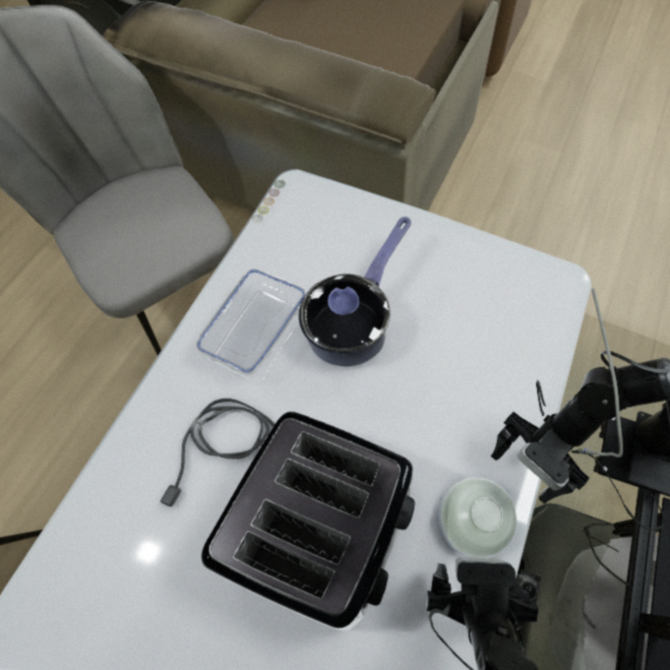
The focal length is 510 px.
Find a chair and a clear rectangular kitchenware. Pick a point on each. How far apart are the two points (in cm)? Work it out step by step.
Chair: pixel (85, 162), depth: about 146.9 cm
Clear rectangular kitchenware: pixel (259, 318), depth: about 96.5 cm
Offset across the image: about 78.8 cm
Depth offset = 146.9 - 96.5 = 50.4 cm
Distance = sqrt(offset across the image^2 + depth offset^2) = sqrt(78.8^2 + 50.4^2) = 93.5 cm
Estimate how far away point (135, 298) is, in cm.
138.5
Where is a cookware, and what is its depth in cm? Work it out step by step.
Position in the image: (360, 316)
Opposite edges: (300, 312), (390, 312)
Size in pixels = 390 - 300 = 90 px
True size: about 16.9 cm
Distance = focal length * true size / size in pixels = 510 * 16.9 / 90 = 95.8 cm
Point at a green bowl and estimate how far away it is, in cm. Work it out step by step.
Position in the image: (471, 508)
Opposite edges: (440, 517), (516, 517)
Size in pixels = 516 - 440 = 76 px
True size: about 12.5 cm
Distance = focal length * true size / size in pixels = 510 * 12.5 / 76 = 83.9 cm
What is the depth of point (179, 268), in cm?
142.1
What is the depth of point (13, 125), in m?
1.292
